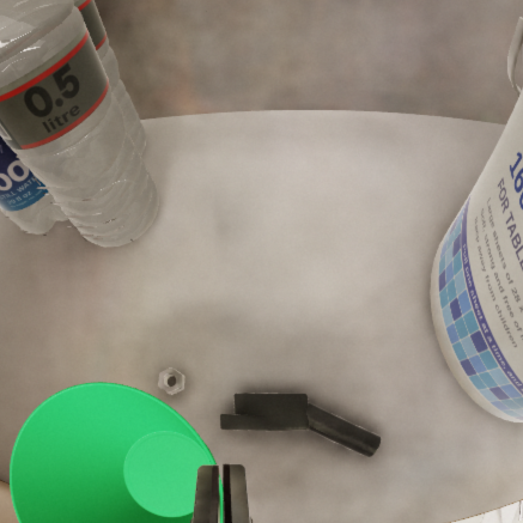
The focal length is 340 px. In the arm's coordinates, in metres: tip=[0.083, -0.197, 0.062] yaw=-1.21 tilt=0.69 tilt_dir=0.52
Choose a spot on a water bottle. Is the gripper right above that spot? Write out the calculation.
Water bottle: pixel (25, 25)
Spot straight below the gripper: (242, 457)
Offset right in the picture ≈ -0.067 m
Offset up in the picture ≈ 0.144 m
Picture right, in the arm's axes = (cos(yaw), sin(yaw)) = (cos(-1.21), sin(-1.21)) = (0.353, -0.936)
Picture up, in the arm's axes = (-sin(yaw), cos(yaw)) = (0.936, 0.353)
Move = offset right × picture right + offset up × picture up = -0.067 × (0.353, -0.936) + 0.144 × (0.936, 0.353) = (0.111, 0.114) m
Goal = tip + move = (0.083, -0.197) + (0.111, 0.114) = (0.194, -0.083) m
Distance to move = √(0.111² + 0.114²) = 0.159 m
Lined up (within 0.02 m)? 0.159 ≥ 0.02, so no
